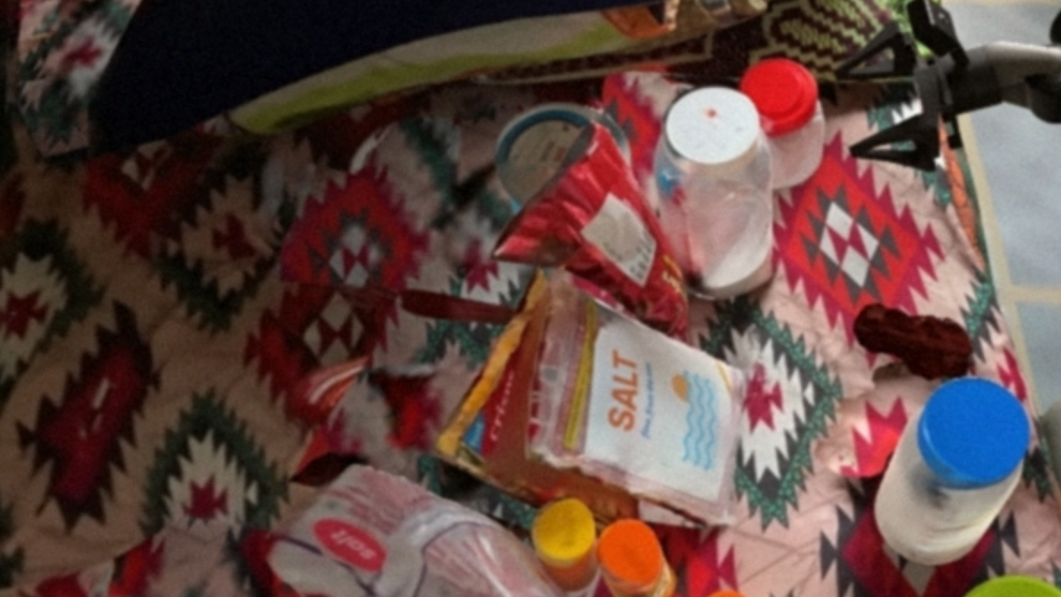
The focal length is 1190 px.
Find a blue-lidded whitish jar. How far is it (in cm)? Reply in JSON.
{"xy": [925, 520], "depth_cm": 83.2}
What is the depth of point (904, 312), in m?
1.011
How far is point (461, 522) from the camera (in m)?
0.830
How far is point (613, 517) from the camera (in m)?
0.916
